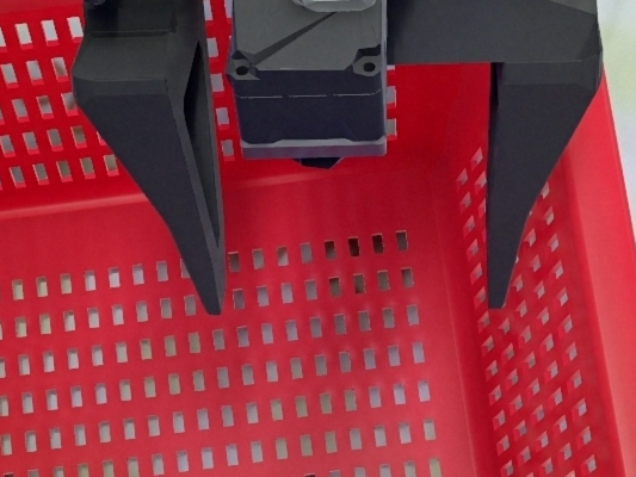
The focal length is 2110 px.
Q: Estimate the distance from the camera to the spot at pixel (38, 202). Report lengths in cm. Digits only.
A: 64.7
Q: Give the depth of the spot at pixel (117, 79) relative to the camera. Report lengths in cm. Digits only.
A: 42.8
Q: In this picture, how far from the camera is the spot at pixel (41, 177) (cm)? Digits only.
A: 65.8
